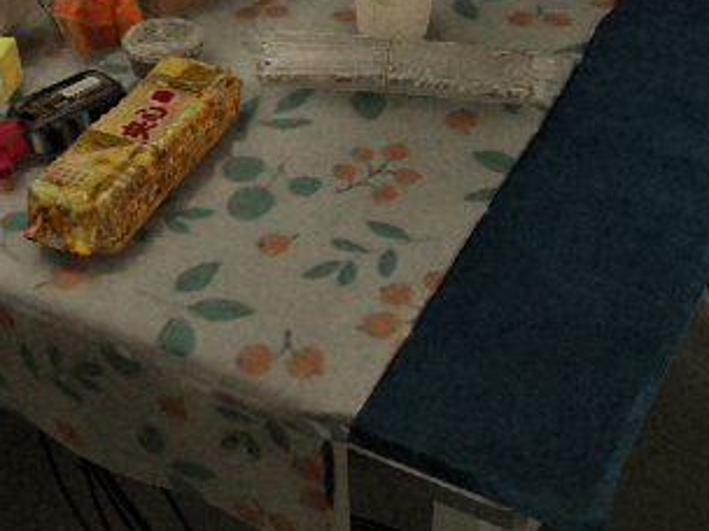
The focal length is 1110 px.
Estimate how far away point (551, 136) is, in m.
0.788
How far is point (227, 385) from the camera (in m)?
0.601
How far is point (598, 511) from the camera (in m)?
0.542
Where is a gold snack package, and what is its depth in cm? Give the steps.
Location: (155, 150)
Edges: (94, 123), (170, 189)
Size in pixels = √((170 - 94)² + (189 - 123)²) = 101 px
Real size ≈ 6.3 cm
Depth = focal length · real size / size in pixels = 1110 · 6.3 / 101 = 69.2 cm
